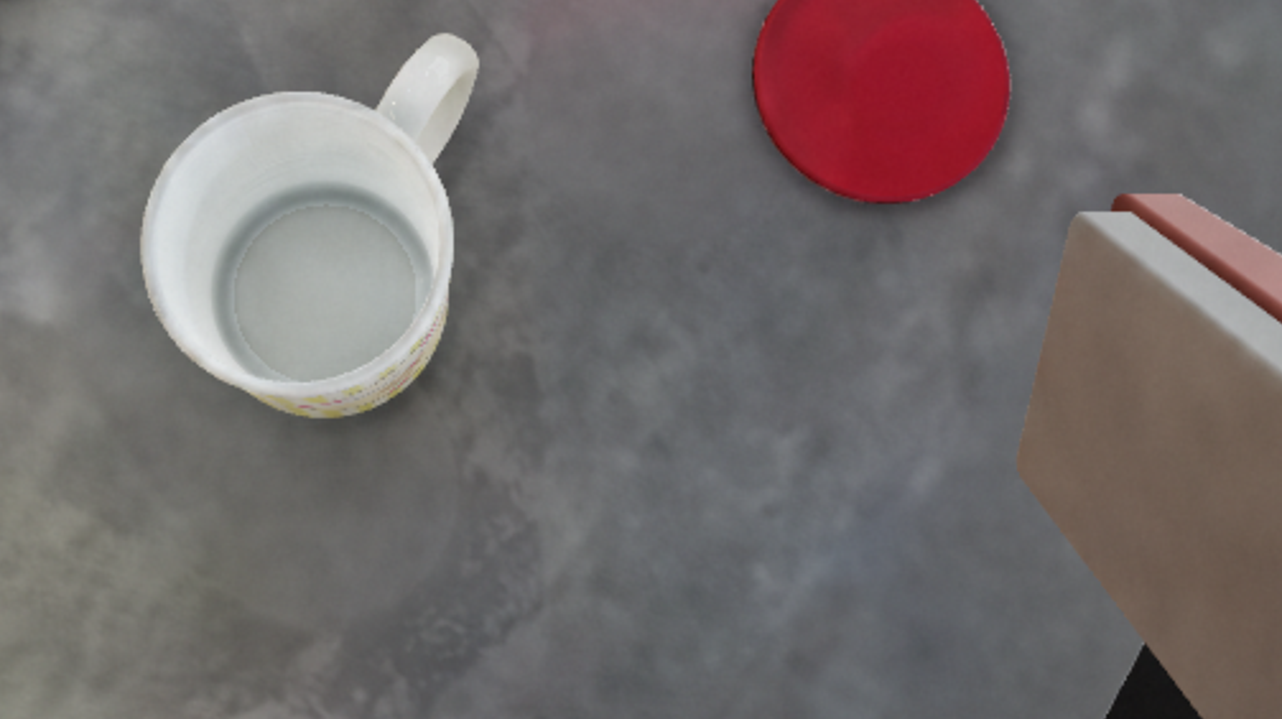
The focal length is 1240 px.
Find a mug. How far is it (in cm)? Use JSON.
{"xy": [342, 212], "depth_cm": 40.4}
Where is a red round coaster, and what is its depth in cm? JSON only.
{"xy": [888, 110], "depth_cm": 41.9}
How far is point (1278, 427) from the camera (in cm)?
5.4
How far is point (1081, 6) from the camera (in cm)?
43.2
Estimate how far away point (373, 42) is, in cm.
42.1
